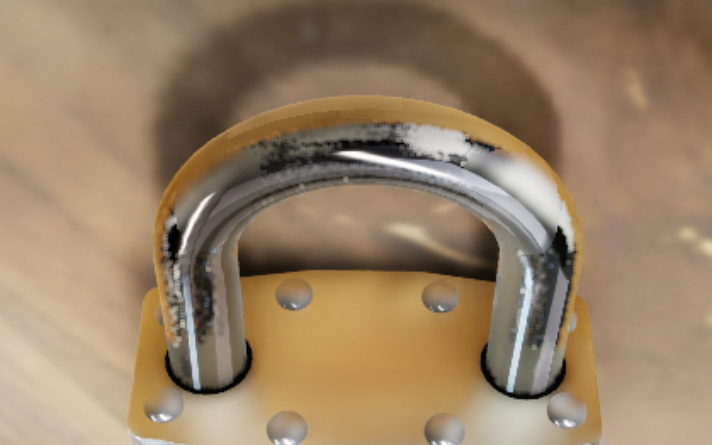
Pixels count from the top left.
Looking at this photo, would you say point (118,235) is nearer to the camera than point (522,196)? (Y/N)
N.
How far into the scene is the metal padlock near (328,439), counting from the camera? I need it in cm.
I'd say 14.8 cm.
Judging from the image, how far is point (651,427) from the metal padlock near (328,439)? I need it in cm.
Around 6.0 cm, point to point.
Camera distance of point (434,316)? I need it in cm.
15.8 cm.
What distance separates point (28,394) from the camera? I need it in cm.
About 18.6 cm.
What's the camera depth reading for point (651,427)? I need it in cm.
Approximately 19.0 cm.
Give me the direct distance from point (434,316) to point (118,235). I need it in cm.
About 3.6 cm.
Checking: how far is point (469,184) from my camera right now? I need it in cm.
Around 12.5 cm.
